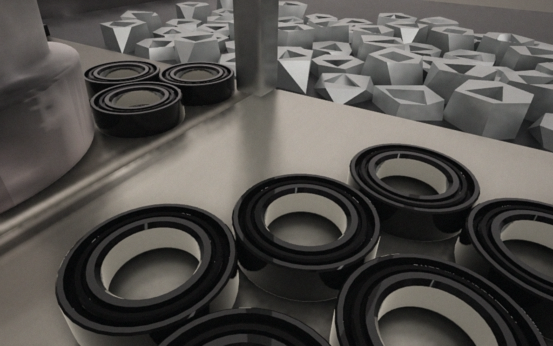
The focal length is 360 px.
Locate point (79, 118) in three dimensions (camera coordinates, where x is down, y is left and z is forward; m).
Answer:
(-0.038, 0.136, 0.250)

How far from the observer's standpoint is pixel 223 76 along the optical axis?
0.347 metres

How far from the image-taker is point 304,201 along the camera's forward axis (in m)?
0.201

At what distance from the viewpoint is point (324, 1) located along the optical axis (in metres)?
1.015

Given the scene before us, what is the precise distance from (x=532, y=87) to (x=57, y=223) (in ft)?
1.393

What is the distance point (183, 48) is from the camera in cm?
47.7

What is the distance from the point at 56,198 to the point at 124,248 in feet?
0.284

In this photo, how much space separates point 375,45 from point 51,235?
1.414 feet

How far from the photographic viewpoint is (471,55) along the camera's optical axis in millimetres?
524

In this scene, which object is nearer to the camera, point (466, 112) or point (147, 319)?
point (147, 319)

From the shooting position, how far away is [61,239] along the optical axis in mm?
190

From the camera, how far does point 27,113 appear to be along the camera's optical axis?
0.203 meters

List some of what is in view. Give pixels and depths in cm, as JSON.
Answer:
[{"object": "ring", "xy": [486, 325], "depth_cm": 13.3}]

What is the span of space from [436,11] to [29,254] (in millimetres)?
1016

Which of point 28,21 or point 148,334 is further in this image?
point 28,21

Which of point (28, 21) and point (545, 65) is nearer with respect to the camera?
point (28, 21)

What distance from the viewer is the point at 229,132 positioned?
0.969ft

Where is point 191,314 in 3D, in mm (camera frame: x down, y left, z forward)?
(51, 31, 131)
